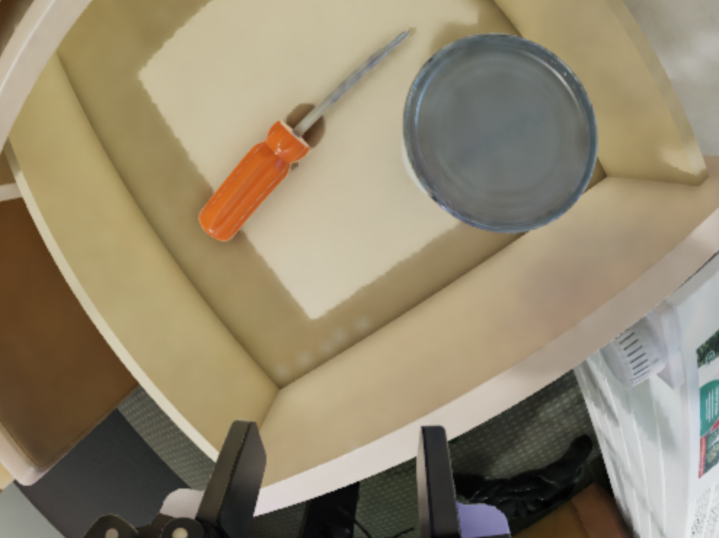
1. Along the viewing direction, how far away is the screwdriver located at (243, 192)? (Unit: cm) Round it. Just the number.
21
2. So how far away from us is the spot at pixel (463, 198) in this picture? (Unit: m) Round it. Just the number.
0.12
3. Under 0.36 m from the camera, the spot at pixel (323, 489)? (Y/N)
Y
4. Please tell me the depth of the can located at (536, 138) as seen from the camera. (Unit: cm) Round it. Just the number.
11
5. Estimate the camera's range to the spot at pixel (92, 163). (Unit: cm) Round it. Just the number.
22
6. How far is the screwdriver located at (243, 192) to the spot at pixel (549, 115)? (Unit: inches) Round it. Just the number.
7
